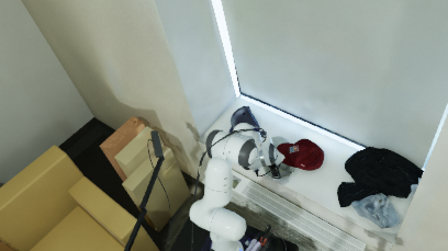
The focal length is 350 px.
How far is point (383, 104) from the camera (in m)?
1.67
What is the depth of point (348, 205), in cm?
176.7
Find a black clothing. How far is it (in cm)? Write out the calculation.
Position in the image: (384, 179)
Endpoints: (375, 148), (381, 192)
Size in pixels = sqrt((381 - 375)**2 + (192 - 148)**2) = 44 px
Actual size ~ 24.3 cm
Distance = focal length * actual size / size in pixels = 350 * 24.3 / 44 = 193.3 cm
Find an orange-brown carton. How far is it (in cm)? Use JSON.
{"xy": [109, 144], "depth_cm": 246.4}
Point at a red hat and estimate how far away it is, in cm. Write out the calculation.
Position in the image: (314, 159)
Endpoints: (296, 167), (304, 138)
Size in pixels = sqrt((304 - 296)**2 + (167 - 138)**2) = 30 px
Actual size ~ 18.3 cm
Distance = focal length * actual size / size in pixels = 350 * 18.3 / 30 = 213.5 cm
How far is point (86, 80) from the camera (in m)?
3.00
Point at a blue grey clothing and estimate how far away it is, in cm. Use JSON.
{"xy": [364, 207], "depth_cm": 167.0}
